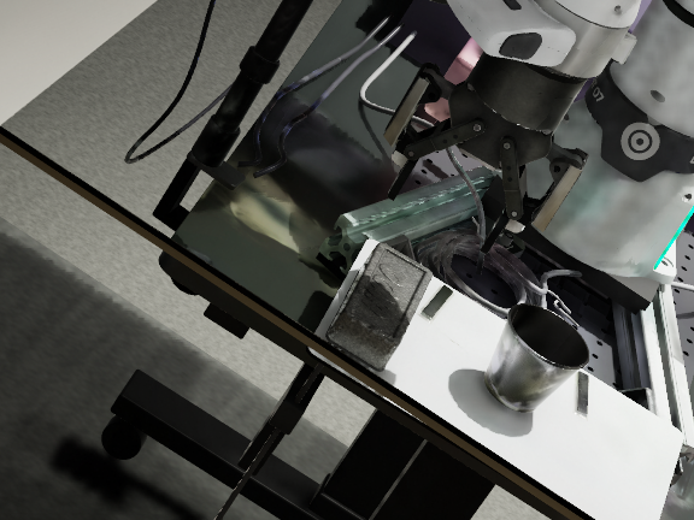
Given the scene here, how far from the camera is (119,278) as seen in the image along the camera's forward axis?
3.874 meters

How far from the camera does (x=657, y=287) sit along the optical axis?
2632 mm

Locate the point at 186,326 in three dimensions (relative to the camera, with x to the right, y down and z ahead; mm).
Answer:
(-204, 85, 3860)

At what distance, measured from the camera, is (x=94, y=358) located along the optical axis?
369.0 centimetres

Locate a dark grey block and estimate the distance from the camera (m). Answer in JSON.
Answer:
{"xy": [382, 296], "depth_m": 2.325}

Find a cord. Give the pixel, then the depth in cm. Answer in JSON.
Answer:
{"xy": [286, 131], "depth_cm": 261.4}

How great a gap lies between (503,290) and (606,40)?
1.514 feet

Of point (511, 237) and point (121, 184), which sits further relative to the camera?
point (121, 184)

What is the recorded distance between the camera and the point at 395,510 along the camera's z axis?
262.0 cm

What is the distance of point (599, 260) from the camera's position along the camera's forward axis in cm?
259.7

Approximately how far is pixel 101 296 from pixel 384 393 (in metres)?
1.758

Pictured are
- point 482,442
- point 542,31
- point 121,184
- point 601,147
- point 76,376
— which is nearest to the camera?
point 542,31

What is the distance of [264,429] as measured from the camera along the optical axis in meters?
2.446

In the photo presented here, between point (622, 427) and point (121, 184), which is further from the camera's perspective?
point (121, 184)

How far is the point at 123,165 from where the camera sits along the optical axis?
13.525 ft

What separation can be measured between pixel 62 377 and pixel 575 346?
1362 millimetres

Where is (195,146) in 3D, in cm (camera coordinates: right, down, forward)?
(-12.4, -9.4, 250.7)

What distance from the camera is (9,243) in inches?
149.81

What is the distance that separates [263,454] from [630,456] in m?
0.289
